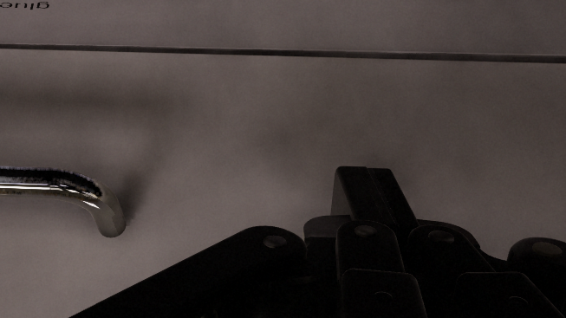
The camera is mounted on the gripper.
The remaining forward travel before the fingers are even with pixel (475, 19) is 82 millimetres.
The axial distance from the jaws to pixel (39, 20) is 80 millimetres.
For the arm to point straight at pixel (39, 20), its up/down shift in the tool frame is 37 millimetres up.
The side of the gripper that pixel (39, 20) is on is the left.
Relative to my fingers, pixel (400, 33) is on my right.
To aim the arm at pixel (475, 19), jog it 52 millimetres right and 38 millimetres up.
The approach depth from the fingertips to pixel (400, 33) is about 76 millimetres.
